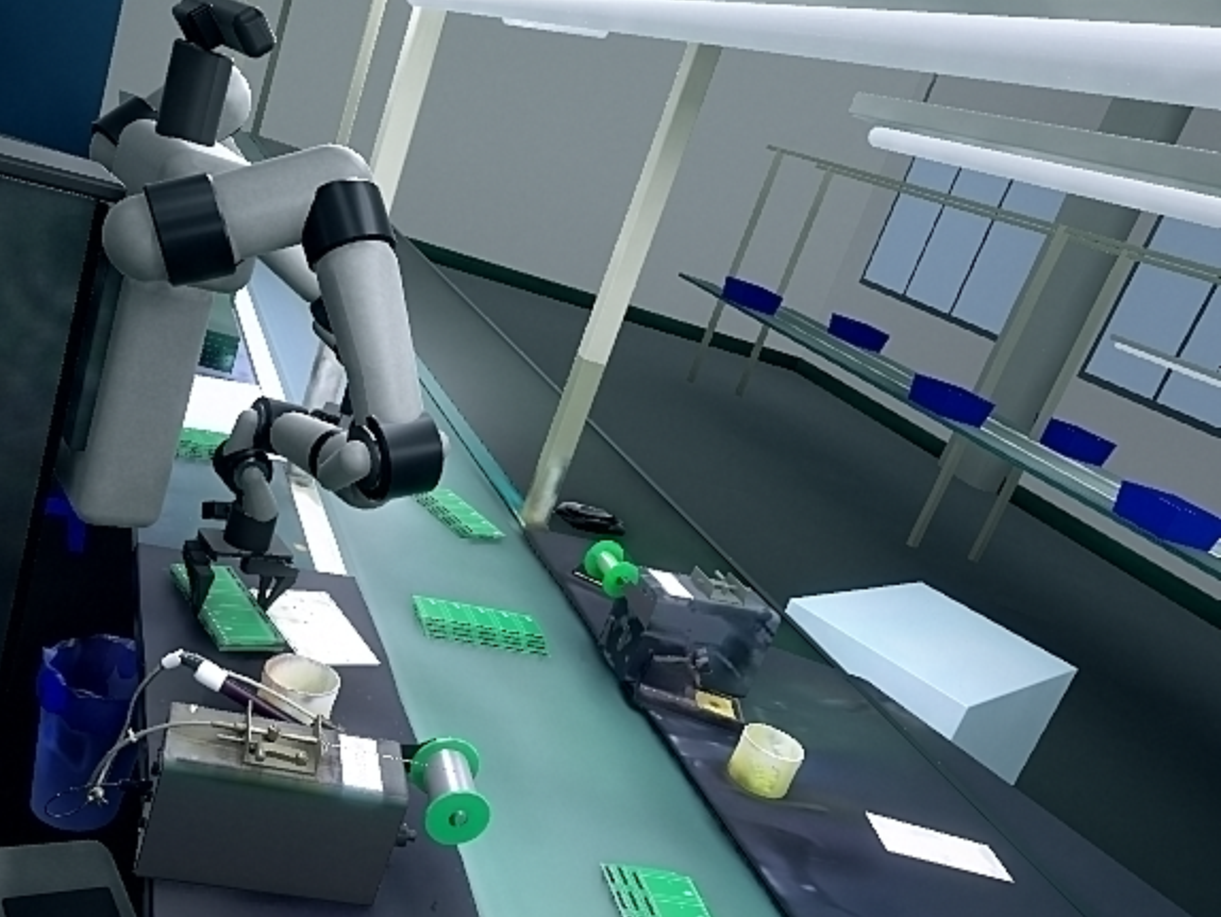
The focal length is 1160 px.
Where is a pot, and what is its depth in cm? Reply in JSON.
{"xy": [773, 775], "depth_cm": 148.9}
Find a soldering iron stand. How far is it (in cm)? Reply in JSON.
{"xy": [679, 675], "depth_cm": 163.8}
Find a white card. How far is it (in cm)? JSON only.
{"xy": [975, 860], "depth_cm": 153.4}
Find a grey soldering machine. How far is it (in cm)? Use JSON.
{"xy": [258, 777], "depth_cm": 96.5}
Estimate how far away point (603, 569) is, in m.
1.64
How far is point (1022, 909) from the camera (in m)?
1.46
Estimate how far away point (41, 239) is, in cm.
112.3
